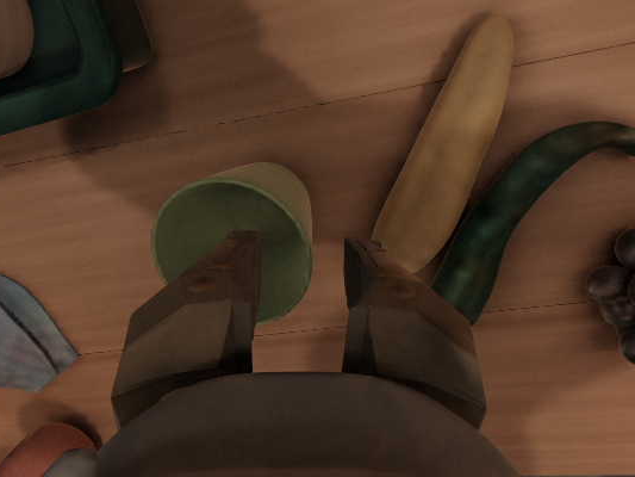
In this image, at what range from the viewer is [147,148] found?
28.9 cm

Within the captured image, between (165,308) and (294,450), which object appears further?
(165,308)

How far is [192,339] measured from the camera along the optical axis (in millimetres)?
109

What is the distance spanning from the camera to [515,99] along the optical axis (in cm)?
24.6

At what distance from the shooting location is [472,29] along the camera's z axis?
0.236 m

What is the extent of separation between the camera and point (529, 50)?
236mm

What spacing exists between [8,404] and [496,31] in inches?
19.10

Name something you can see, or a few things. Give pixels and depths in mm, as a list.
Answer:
- dark green curved vegetable (520,181): 242 mm

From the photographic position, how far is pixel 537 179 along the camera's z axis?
23.8cm

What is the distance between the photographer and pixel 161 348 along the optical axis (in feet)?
0.357

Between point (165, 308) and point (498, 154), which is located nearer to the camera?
point (165, 308)

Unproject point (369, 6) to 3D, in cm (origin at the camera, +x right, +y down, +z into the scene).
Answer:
(2.7, -12.0, 23.8)

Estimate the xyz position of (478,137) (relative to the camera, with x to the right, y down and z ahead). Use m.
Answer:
(0.079, -0.049, 0.225)

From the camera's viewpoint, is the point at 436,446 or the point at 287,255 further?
the point at 287,255

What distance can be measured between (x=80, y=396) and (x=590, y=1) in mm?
455

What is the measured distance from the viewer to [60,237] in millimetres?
328

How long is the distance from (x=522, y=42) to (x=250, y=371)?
0.215 m

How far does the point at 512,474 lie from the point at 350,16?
0.743 feet
